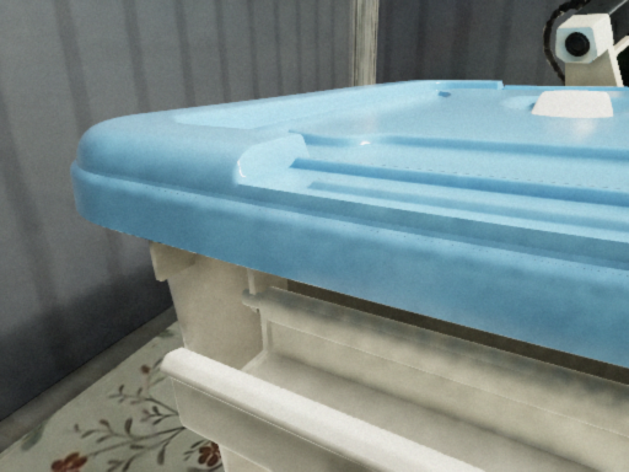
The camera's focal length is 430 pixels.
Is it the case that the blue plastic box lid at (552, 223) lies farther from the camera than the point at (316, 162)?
No.
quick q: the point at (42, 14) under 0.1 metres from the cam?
No.
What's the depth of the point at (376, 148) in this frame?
0.112 metres.
